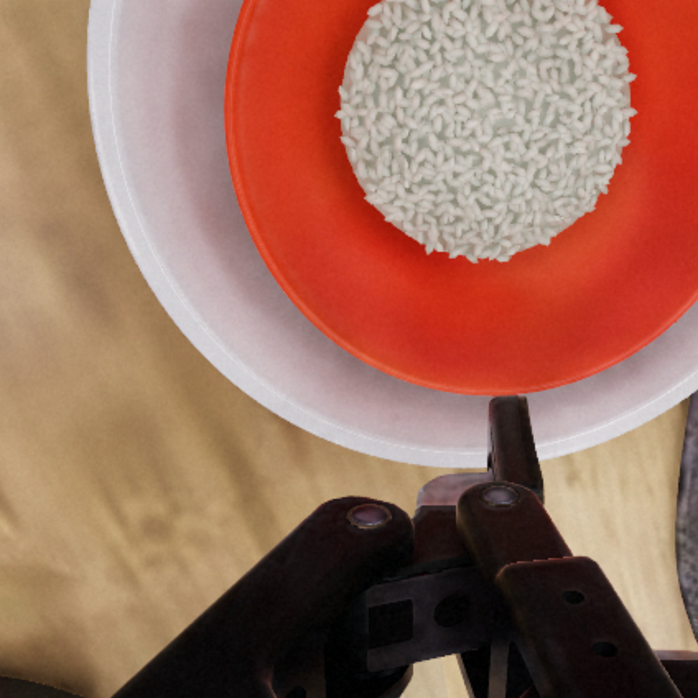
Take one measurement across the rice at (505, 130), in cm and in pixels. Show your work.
Physical size ≈ 6.6 cm
Edges: (342, 130), (630, 130)
Size in pixels = 630 − 342 = 288 px
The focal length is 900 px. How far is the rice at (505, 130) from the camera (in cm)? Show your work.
Depth = focal length × physical size ÷ size in pixels = 900 × 6.6 ÷ 288 = 20.6 cm
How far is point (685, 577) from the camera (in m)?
0.292
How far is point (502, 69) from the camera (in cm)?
19.8
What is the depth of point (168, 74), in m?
0.179
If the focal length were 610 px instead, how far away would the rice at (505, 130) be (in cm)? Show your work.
Depth = focal length × physical size ÷ size in pixels = 610 × 6.6 ÷ 288 = 14.0 cm
